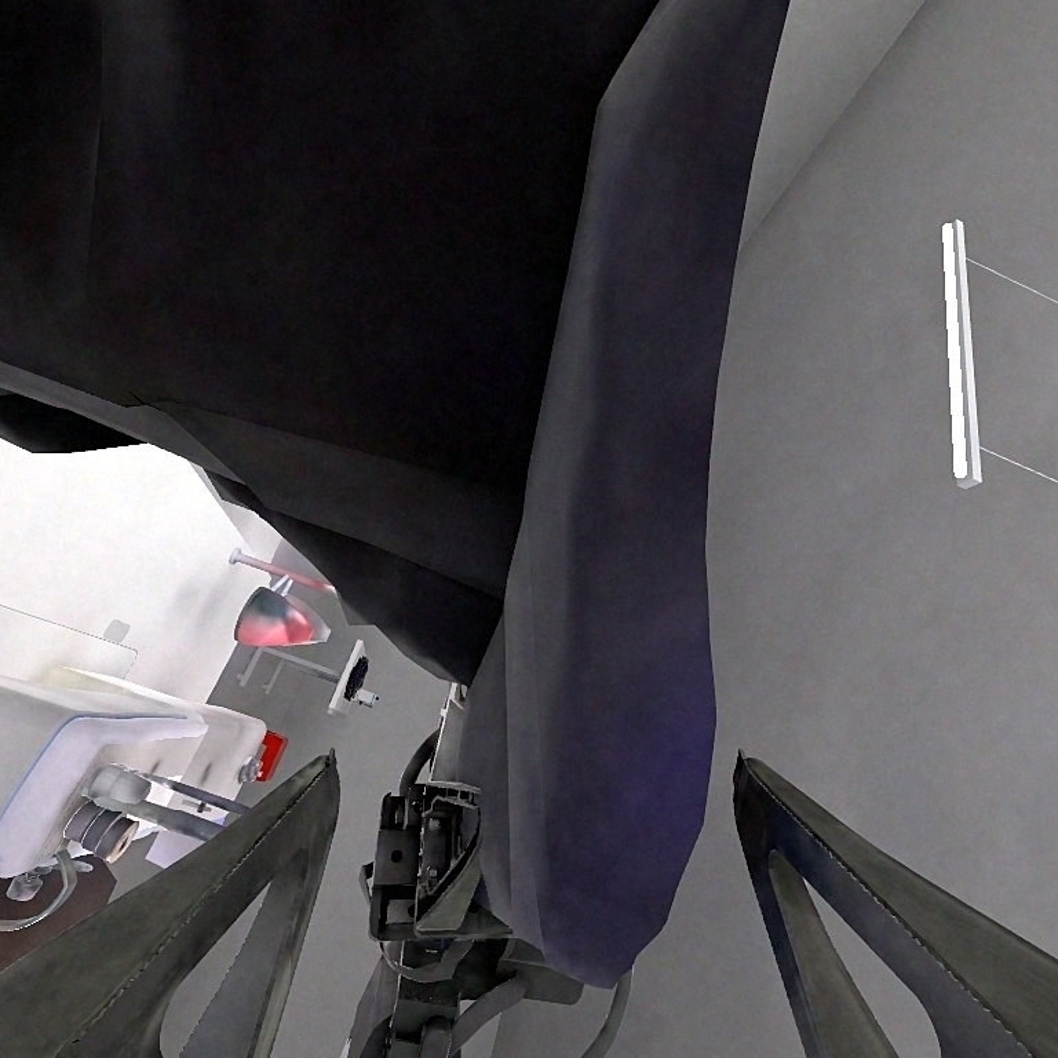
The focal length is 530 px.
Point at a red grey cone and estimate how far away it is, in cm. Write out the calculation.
Position in the image: (285, 623)
Edges: (245, 610), (302, 641)
Apparent size = sqrt((302 - 245)**2 + (641 - 610)**2) = 65 px
Actual size ~ 9.9 cm
Distance from the camera = focal length * actual size / apparent size = 530 * 9.9 / 65 = 80.7 cm
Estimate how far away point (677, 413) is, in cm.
7.0
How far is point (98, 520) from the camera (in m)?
0.583
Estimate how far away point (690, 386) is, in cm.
6.9
